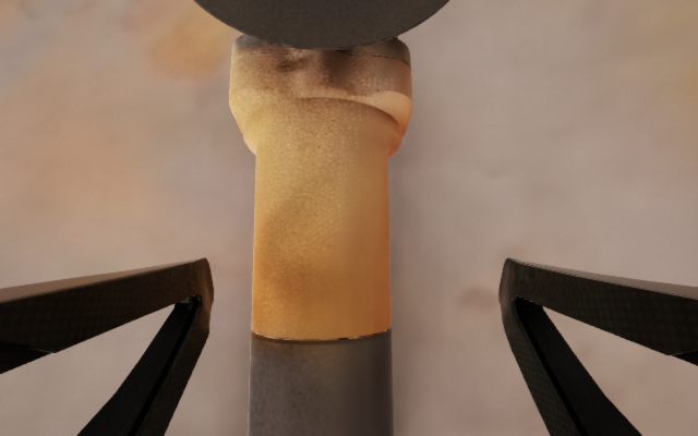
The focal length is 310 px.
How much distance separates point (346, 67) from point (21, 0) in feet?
0.81

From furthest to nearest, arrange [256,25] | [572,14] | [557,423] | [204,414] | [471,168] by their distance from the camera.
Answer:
1. [572,14]
2. [471,168]
3. [204,414]
4. [256,25]
5. [557,423]

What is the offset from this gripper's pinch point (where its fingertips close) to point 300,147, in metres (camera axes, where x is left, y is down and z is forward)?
(0.018, -0.042, 0.012)

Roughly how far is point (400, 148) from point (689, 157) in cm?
17.0

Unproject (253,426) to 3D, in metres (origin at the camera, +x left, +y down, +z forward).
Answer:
(0.031, 0.069, 0.100)

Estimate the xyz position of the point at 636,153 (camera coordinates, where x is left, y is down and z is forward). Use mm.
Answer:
(-169, -38, 180)

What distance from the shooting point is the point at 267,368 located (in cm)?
9.8

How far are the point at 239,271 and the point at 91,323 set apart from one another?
11.5 cm

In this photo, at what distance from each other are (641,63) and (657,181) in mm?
78

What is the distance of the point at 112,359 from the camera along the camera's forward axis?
15.4 centimetres

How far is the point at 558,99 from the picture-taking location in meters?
0.19

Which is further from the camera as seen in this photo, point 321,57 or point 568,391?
point 321,57

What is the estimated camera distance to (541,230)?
0.17 m

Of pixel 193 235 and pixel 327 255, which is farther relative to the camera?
pixel 193 235

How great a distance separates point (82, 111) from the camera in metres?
0.18

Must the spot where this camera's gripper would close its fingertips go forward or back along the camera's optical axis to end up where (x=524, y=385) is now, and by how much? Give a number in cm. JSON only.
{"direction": "forward", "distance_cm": 6.2}

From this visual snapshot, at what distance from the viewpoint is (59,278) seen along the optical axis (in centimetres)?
16.2

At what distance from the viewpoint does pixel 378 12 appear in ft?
0.29

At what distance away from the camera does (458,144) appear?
0.18 meters

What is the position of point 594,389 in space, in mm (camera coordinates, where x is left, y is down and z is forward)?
(-54, 38, 67)

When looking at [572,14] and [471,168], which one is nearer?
[471,168]

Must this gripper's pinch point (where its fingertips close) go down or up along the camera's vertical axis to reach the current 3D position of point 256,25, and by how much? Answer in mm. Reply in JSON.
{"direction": "up", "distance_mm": 73}

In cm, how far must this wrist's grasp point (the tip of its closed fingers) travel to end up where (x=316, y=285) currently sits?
1.4

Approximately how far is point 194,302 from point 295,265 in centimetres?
3.0

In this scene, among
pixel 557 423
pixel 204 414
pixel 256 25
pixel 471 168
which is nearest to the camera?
pixel 557 423

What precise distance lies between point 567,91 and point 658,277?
117 mm

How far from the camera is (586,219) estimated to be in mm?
171
